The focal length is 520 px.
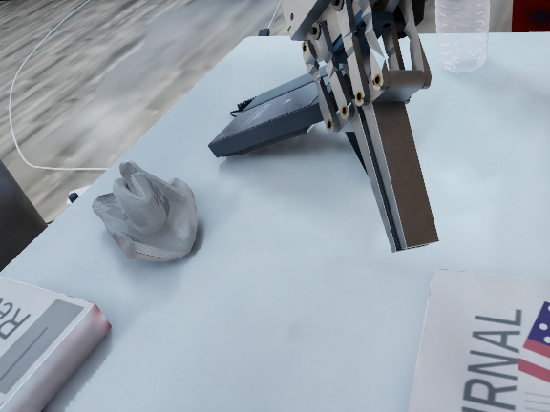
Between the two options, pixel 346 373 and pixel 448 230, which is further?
pixel 448 230

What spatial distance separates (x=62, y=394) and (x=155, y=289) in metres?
0.117

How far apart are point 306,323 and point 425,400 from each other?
0.130 m

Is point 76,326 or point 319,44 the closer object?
point 319,44

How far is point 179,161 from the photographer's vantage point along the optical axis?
2.192ft

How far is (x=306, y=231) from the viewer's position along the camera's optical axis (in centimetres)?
51.6

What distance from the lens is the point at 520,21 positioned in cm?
152.1

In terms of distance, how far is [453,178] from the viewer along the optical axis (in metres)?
0.523

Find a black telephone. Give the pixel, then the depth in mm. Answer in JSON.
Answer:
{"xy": [256, 133], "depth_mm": 574}

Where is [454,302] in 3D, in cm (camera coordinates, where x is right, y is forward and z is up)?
(13.1, 37.1, -7.0)

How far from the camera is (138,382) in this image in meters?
0.427

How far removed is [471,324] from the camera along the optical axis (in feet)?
1.162

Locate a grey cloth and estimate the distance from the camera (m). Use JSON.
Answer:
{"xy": [137, 227], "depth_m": 0.528}

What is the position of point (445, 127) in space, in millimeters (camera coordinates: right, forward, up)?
(198, 592, 91)

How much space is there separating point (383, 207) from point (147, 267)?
321mm

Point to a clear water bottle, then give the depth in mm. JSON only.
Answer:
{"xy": [454, 16], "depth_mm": 623}

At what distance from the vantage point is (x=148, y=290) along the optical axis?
19.89 inches

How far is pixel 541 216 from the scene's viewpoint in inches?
18.00
